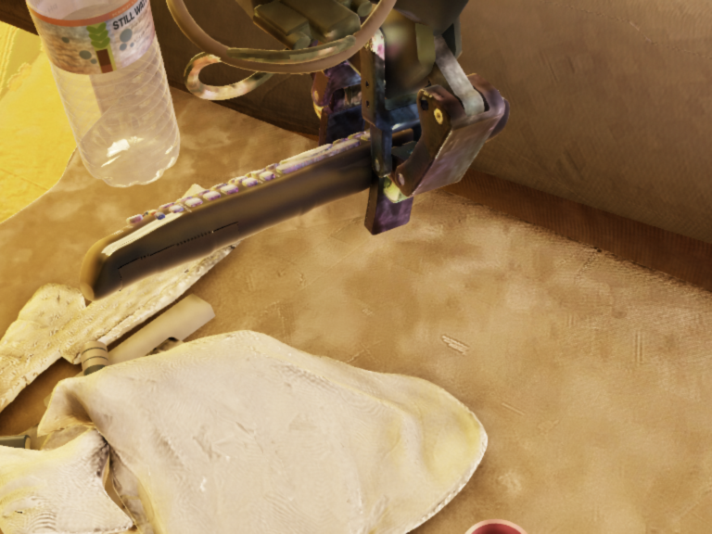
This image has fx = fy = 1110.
Query: Please compare the clear bottle at (123, 101) and the black remote control at (298, 185) and say which is nearer to the camera.
A) the clear bottle
B) the black remote control
Result: B
Query: Please compare the surface at (502, 8) and the surface at (139, 383) and say which is nearer to the camera.
A) the surface at (502, 8)
B) the surface at (139, 383)
Result: B
Query: Please compare the surface at (525, 252) and the surface at (550, 502) and say which is nearer to the camera.
A) the surface at (525, 252)
B) the surface at (550, 502)
Result: B
Query: How far away from the viewer does the surface at (437, 353) sit?
A) 2855 millimeters
B) 592 millimeters
C) 6273 millimeters
D) 1300 millimeters
Result: B
